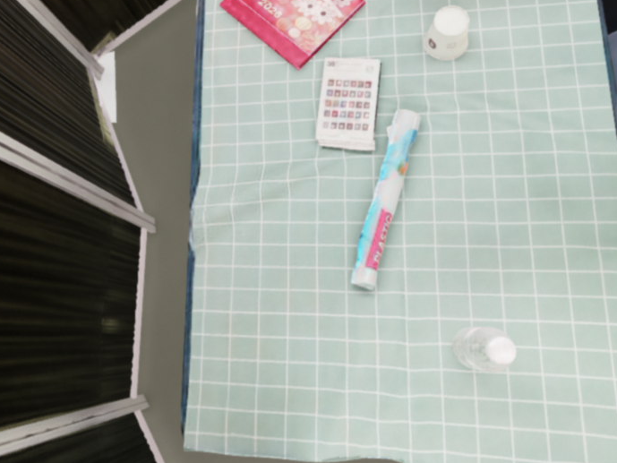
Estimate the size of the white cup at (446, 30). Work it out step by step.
True size ≈ 9.3 cm
Edges: (445, 59), (447, 6)
Size in the image = √((447 − 445)² + (59 − 6)²) = 53 px
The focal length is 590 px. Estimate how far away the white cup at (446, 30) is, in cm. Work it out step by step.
Distance from the camera = focal length × true size / size in the image = 590 × 9.3 / 53 = 103.5 cm
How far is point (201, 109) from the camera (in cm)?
111.3
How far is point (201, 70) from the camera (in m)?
1.135
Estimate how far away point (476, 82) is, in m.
1.013
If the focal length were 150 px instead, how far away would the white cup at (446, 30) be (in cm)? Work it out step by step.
Distance from the camera = focal length × true size / size in the image = 150 × 9.3 / 53 = 26.3 cm
